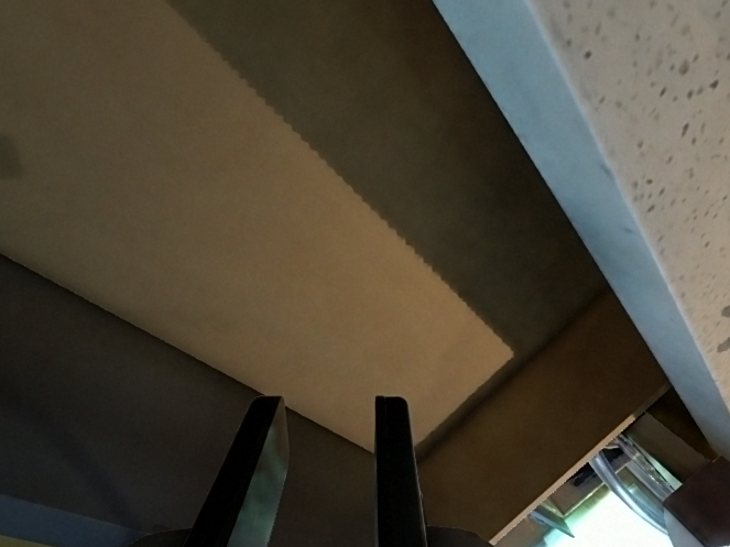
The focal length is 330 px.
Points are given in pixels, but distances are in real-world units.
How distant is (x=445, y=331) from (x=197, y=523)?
337 mm

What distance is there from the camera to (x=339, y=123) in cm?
25.0

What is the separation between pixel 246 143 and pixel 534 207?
0.915 feet

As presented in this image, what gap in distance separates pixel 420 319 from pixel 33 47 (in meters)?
0.357

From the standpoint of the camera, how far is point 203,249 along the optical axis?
0.269 m

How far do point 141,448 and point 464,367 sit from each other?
0.314m

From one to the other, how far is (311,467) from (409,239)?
0.229 m

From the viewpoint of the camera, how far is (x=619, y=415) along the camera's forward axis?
329 mm

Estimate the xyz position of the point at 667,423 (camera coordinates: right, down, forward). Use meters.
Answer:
(0.302, 0.143, 0.336)

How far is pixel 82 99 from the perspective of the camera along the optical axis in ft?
0.683

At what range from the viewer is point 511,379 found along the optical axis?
426mm

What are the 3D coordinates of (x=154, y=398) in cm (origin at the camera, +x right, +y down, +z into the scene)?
(-15.0, 8.6, 25.1)

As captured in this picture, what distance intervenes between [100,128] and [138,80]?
4.1 cm

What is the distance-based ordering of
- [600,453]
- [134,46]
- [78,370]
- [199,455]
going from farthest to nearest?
[600,453] → [199,455] → [78,370] → [134,46]

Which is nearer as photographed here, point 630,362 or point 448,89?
point 448,89

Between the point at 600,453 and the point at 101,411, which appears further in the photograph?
the point at 600,453

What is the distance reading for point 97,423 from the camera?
0.211m

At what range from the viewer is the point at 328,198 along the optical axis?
0.275m

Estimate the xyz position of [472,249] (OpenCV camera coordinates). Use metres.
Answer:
(0.112, -0.029, 0.332)

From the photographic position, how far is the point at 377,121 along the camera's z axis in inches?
10.08

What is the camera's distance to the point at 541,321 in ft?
1.316

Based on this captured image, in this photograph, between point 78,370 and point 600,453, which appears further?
point 600,453

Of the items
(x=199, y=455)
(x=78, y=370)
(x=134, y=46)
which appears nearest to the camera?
(x=134, y=46)
